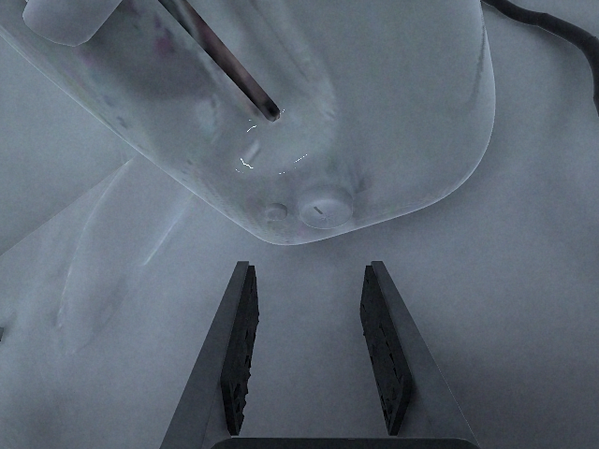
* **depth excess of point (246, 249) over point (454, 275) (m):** 0.08
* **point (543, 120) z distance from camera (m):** 0.13
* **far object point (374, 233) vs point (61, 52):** point (374, 233)
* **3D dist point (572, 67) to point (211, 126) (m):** 0.16
